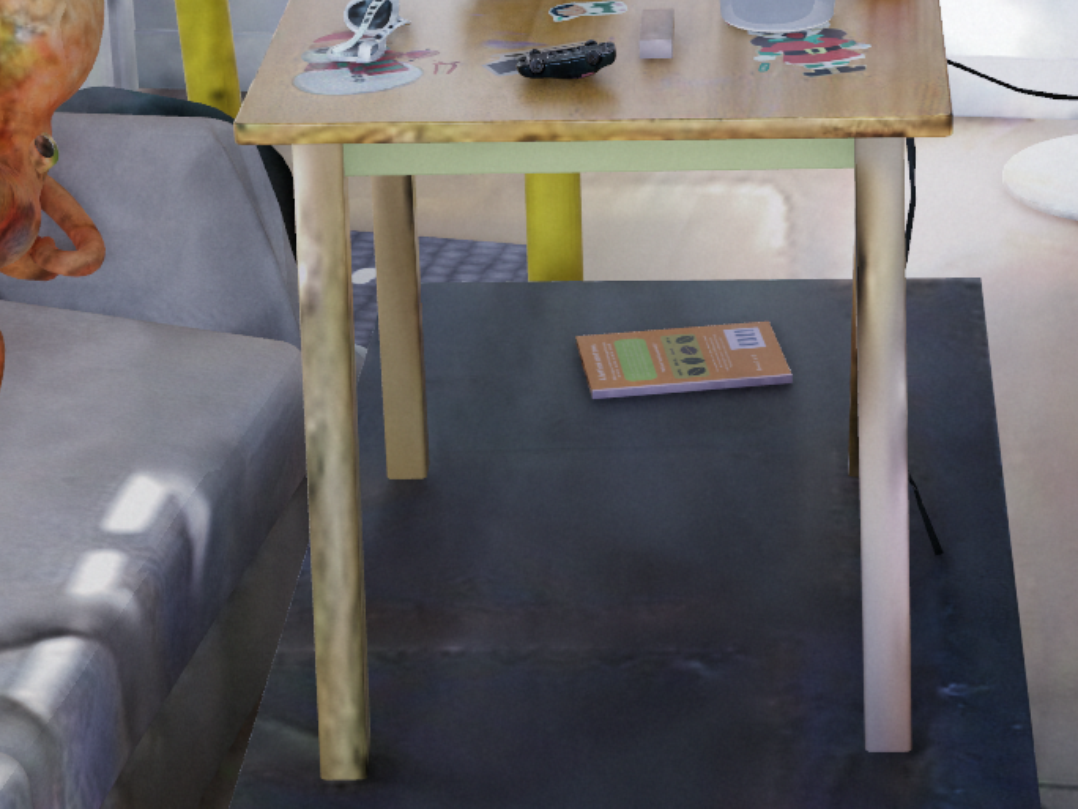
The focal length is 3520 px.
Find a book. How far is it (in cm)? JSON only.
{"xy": [700, 360], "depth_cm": 339.2}
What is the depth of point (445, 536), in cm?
306.5
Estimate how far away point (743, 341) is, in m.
3.433
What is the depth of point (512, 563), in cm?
301.4
